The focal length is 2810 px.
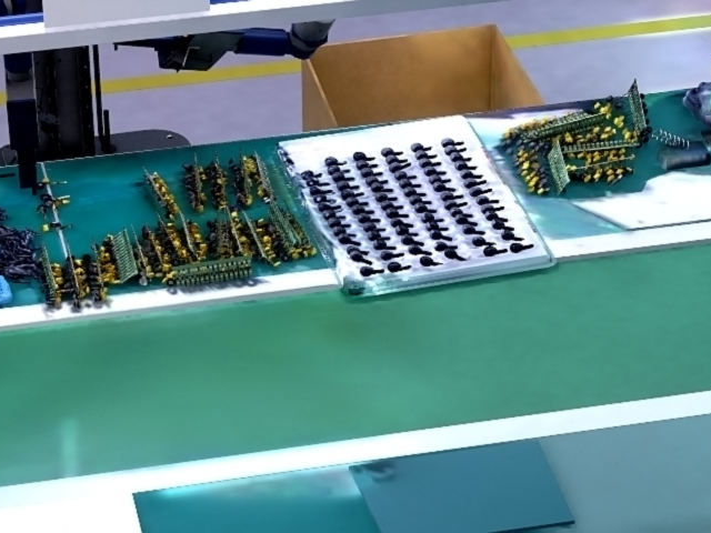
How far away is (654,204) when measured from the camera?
4.349m

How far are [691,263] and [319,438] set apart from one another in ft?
2.314

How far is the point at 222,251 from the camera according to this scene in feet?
13.858

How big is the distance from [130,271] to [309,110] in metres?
0.900

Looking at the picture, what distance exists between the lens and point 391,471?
12.412ft

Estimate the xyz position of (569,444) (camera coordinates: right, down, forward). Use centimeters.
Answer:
(29.2, 24.4, 384.2)

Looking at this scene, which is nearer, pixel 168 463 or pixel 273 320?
pixel 168 463

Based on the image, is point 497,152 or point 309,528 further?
point 497,152

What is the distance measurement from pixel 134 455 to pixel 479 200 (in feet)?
2.564

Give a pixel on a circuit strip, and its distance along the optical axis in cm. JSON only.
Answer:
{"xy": [637, 132], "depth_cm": 452.6}

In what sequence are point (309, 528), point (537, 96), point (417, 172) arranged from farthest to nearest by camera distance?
1. point (537, 96)
2. point (417, 172)
3. point (309, 528)

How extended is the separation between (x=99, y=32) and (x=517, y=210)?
0.929 meters

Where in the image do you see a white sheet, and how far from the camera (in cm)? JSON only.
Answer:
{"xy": [640, 208], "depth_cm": 434.1}

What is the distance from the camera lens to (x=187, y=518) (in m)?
3.710

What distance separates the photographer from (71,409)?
3.928 metres

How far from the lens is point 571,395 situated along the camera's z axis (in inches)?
155.52

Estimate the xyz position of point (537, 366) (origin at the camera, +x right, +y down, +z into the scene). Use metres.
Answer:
(0.259, 0.143, 4.009)

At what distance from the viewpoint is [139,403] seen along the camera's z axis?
12.922 ft

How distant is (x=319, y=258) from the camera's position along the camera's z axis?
423.4cm
